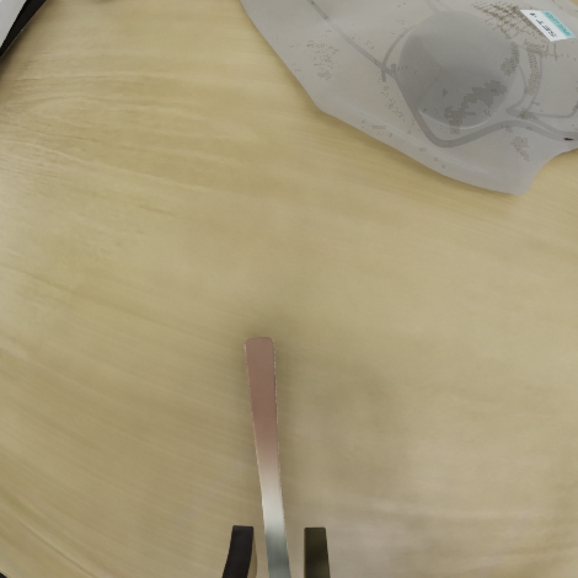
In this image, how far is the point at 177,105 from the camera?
237 mm

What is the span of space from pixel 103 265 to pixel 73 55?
0.706 feet

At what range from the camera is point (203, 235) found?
0.206 metres

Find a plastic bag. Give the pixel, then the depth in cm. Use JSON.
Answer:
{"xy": [506, 51], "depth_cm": 19.7}

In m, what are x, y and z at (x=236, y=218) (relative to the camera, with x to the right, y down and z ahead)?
(-0.028, -0.038, 0.209)

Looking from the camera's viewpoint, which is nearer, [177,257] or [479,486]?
[479,486]

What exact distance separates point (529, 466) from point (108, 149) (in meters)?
0.308

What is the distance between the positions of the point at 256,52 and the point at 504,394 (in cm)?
27.4

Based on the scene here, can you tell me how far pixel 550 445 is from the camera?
0.165 metres

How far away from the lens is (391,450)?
0.170 meters

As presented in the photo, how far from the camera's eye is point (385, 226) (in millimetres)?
205

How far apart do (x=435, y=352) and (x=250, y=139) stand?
0.160 metres

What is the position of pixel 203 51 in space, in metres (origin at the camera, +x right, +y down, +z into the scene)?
(-0.065, -0.178, 0.255)

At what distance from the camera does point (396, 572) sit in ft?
0.493

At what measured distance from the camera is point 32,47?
0.277 metres

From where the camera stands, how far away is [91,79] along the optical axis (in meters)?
0.252

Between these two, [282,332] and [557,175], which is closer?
[282,332]

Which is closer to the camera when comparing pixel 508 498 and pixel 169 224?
pixel 508 498
